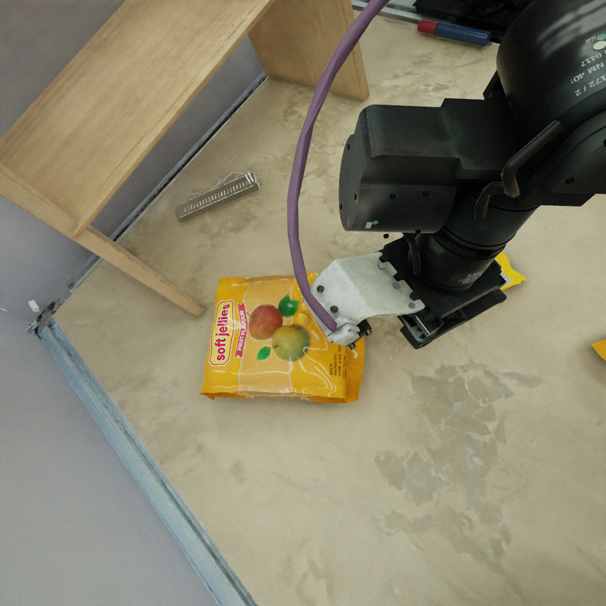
**Question:** In this picture, how far from the camera is the long narrow bar at (210, 199)? Tell me briefly.
**Answer:** I'd estimate 0.57 metres.

**Question:** i need the depth for the blue cylinder at (484, 39)
Tell me briefly.
**Answer:** I'd estimate 0.52 metres.

**Question:** Tell me the distance between the camera and pixel (102, 142). Tell me briefly.
**Answer:** That's 0.37 metres.

**Question:** Does the camera see pixel (435, 0) from a shorter distance than pixel (155, 48)?
**Answer:** No

**Question:** camera to pixel (405, 573) distance pls
Tell me briefly.
**Answer:** Depth: 0.34 metres.

**Question:** Farther one, pixel (599, 237) or pixel (89, 264)? Tell me briefly.
**Answer:** Pixel (89, 264), I'd say.

**Question:** What distance is pixel (435, 564) from the camera at? Tell me briefly.
**Answer:** Estimated at 0.34 metres.

